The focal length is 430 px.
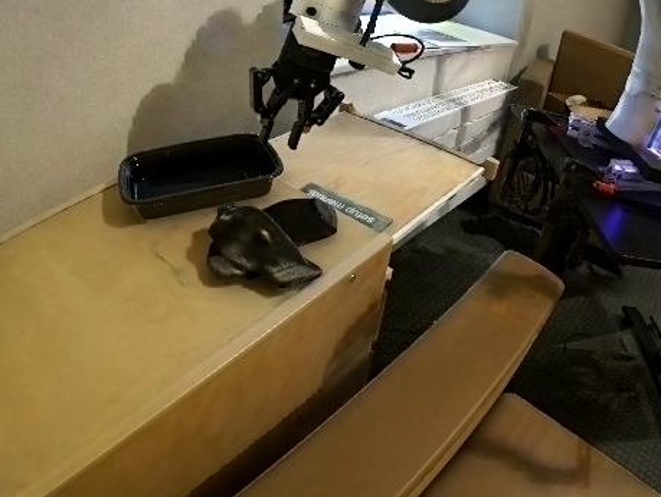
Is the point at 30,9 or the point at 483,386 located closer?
the point at 483,386

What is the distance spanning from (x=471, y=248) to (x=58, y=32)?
5.285 ft

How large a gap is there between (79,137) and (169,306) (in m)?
0.402

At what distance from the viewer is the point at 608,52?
1.588 m

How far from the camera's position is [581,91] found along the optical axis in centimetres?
176.4

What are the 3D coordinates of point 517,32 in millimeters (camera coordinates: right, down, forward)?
(812, -950, 1613)

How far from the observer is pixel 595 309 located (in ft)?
4.897

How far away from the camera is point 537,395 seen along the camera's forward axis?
3.884 feet

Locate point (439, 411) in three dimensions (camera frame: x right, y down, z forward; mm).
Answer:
(106, 156, 389)

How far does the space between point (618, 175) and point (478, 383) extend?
1.657ft

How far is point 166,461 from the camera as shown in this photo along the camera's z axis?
36.4 centimetres

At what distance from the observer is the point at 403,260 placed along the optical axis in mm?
1648

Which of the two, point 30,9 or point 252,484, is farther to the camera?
point 30,9

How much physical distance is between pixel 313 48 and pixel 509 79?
166.2cm

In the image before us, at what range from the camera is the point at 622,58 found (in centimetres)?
156.2

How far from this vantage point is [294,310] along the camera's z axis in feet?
1.394

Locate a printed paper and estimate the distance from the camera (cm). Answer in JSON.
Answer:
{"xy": [426, 32], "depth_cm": 144.4}

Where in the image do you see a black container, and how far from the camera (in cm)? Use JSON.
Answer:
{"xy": [209, 167], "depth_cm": 64.1}
